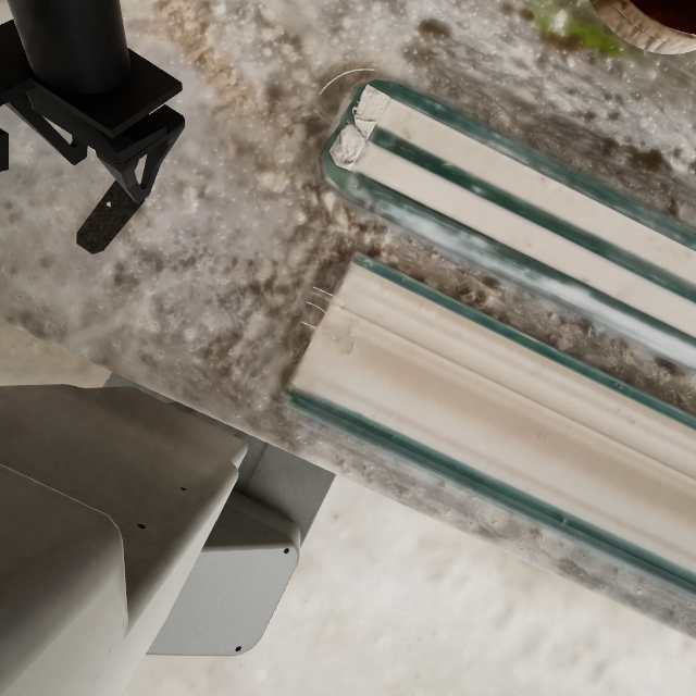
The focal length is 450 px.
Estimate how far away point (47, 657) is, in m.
0.070
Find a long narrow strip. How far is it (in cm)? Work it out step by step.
Pixel: (587, 253)
Edges: (501, 275), (556, 164)
Span in pixels = sqrt((556 - 501)^2 + (275 - 164)^2) = 124 px
True span: about 12.3 cm
Distance = focal length * true span / span in pixels = 450 * 12.3 / 124 = 44.6 cm
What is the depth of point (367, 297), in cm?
41.0
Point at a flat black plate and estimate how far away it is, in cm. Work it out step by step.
Pixel: (89, 238)
Edges: (93, 209), (121, 229)
Span in pixels = sqrt((121 - 93)^2 + (229 - 209)^2) = 34 px
True span: about 3.0 cm
Distance = focal length * true span / span in pixels = 450 * 3.0 / 34 = 39.7 cm
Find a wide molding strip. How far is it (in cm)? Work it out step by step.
Pixel: (523, 436)
Edges: (480, 490), (548, 344)
Span in pixels = sqrt((548 - 480)^2 + (490 - 344)^2) = 161 px
True span: about 14.8 cm
Distance = focal length * true span / span in pixels = 450 * 14.8 / 161 = 41.4 cm
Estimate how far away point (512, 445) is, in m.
0.414
